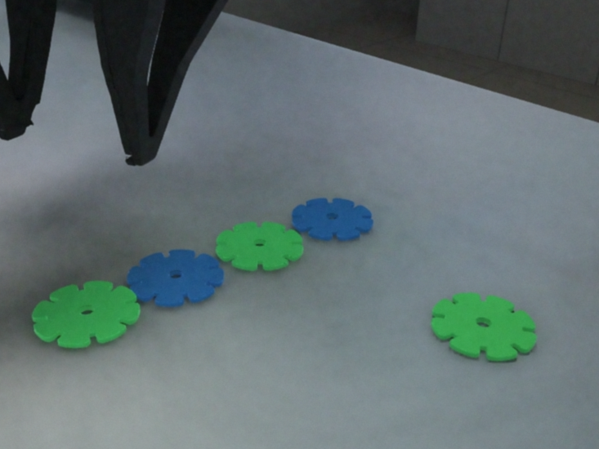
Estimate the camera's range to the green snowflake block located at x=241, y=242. 26.0 centimeters
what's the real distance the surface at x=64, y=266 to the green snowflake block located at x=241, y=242 6.4 centimeters
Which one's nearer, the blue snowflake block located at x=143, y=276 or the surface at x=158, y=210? The blue snowflake block located at x=143, y=276
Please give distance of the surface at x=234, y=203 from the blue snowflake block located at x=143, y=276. 6.5 centimeters
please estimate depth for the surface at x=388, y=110 39.5 centimeters
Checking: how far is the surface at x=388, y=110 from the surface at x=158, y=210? 16.6 centimeters
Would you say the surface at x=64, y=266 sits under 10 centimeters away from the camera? No
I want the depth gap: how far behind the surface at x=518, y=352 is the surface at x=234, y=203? 7.9 centimeters
